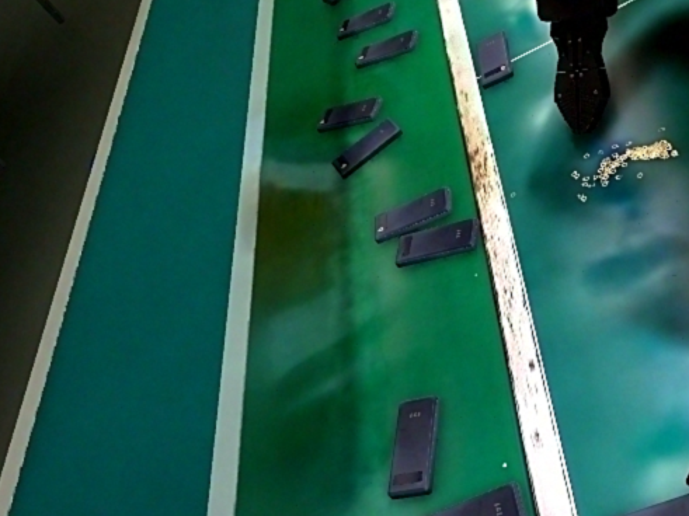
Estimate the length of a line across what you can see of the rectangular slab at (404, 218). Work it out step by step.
True size ≈ 11.4 cm
Edge pixels: (374, 231), (451, 199)
Size in the image = √((451 − 374)² + (231 − 199)²) = 83 px
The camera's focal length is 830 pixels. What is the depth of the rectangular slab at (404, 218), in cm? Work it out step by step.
Depth = focal length × true size ÷ size in the image = 830 × 11.4 ÷ 83 = 114.0 cm
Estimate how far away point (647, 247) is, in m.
0.89
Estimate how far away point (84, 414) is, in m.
1.20
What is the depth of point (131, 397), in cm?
116.8
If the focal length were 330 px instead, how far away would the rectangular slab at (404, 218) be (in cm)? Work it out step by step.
Depth = focal length × true size ÷ size in the image = 330 × 11.4 ÷ 83 = 45.3 cm
